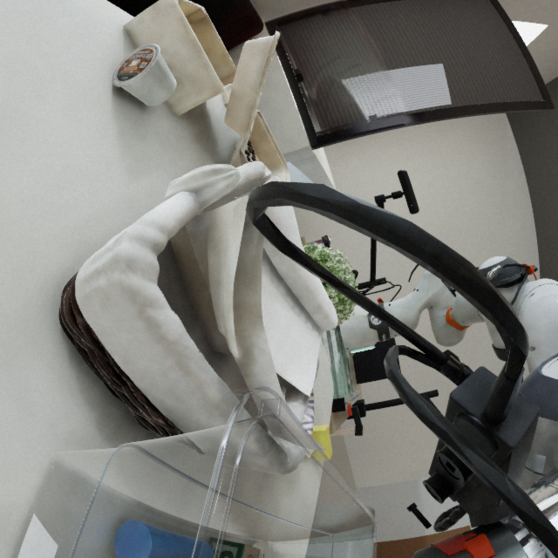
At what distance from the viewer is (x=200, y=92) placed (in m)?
0.238

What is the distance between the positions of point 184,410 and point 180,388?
0.74 inches

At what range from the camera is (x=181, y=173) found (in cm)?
25.3

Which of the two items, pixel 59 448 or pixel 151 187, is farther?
pixel 151 187

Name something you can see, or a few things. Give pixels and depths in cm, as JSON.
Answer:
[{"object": "small white cup", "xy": [149, 84], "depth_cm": 17.1}, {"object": "takeout clamshell box", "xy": [253, 54], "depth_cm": 21.9}]

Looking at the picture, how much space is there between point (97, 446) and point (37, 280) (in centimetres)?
9.2

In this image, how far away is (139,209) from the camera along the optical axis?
0.613 feet

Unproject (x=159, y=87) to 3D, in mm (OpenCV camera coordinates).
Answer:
(-103, -164, 182)

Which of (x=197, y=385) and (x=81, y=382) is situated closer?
(x=197, y=385)

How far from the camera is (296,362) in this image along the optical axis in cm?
17.5

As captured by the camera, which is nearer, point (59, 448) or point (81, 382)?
point (59, 448)

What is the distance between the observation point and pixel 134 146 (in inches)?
7.47

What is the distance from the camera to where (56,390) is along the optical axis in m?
0.096

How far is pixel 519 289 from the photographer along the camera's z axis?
0.346 m

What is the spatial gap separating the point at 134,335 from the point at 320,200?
0.227 feet

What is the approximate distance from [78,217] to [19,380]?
98 millimetres

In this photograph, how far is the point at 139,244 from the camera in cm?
7.3

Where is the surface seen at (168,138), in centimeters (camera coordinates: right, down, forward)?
(-11.1, -14.2, 23.9)
